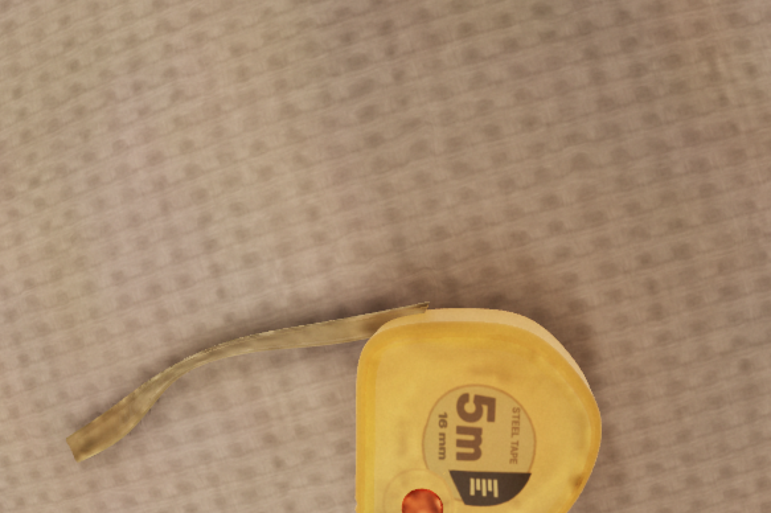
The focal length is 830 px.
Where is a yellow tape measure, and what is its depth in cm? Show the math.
Position in the image: (507, 444)
Endpoints: (355, 442), (600, 446)
Span in pixels = sqrt((600 - 355)**2 + (446 - 442)**2) = 245 px
Actual span ~ 6.4 cm
Distance from the camera = focal length * actual span / span in pixels = 830 * 6.4 / 245 = 21.7 cm
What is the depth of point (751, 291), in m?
0.245
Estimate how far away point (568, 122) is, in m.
0.237
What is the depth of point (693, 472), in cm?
25.5
